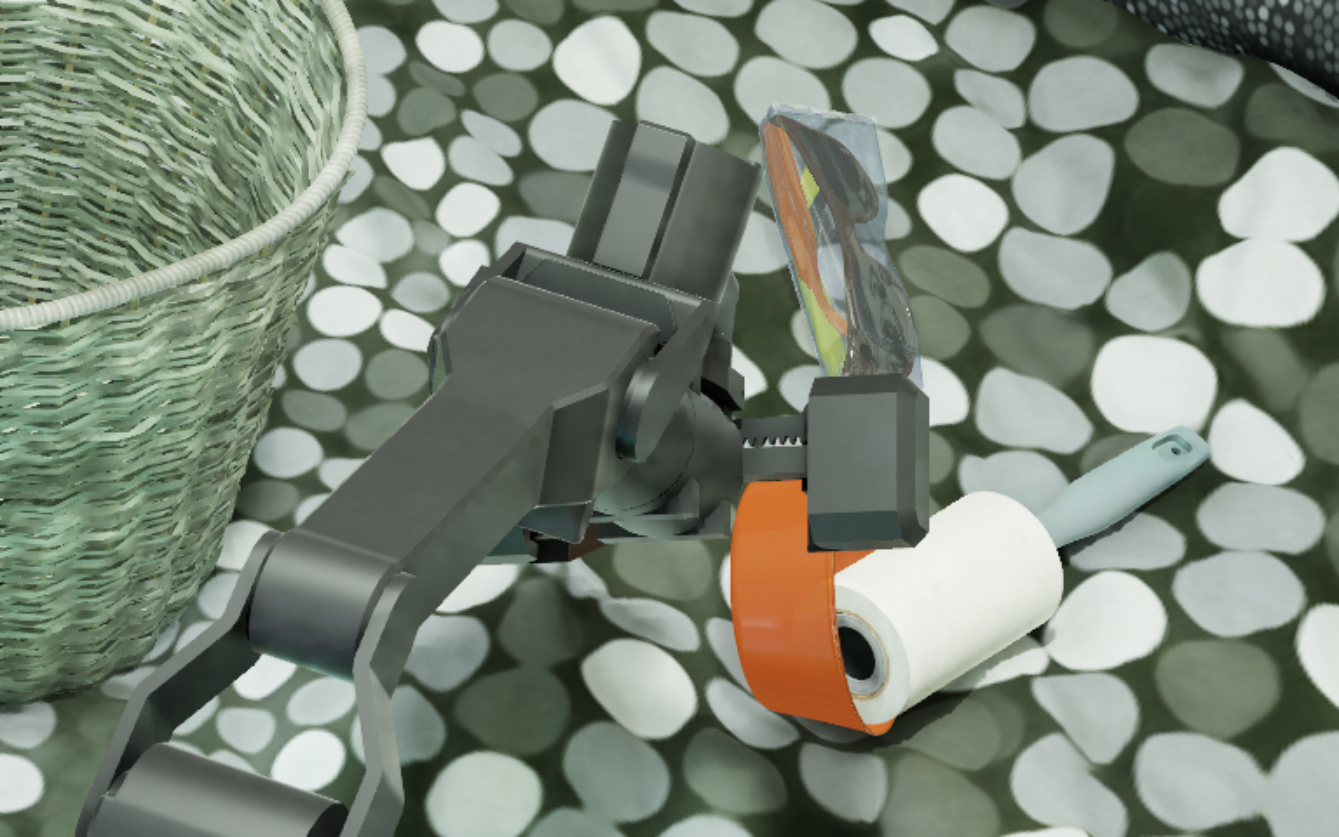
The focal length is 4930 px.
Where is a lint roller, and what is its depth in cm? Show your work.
Location: (982, 586)
Opposite edges: (978, 492), (1054, 612)
Span in pixels = sqrt((1054 - 978)**2 + (612 - 492)**2) = 142 px
Physical span ~ 5.8 cm
Distance = focal length * physical span / span in pixels = 4930 * 5.8 / 142 = 201.4 cm
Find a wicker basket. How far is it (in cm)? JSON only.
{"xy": [218, 333], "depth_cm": 184.9}
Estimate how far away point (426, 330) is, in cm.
213.7
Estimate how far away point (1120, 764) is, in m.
1.979
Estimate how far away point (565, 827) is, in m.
1.921
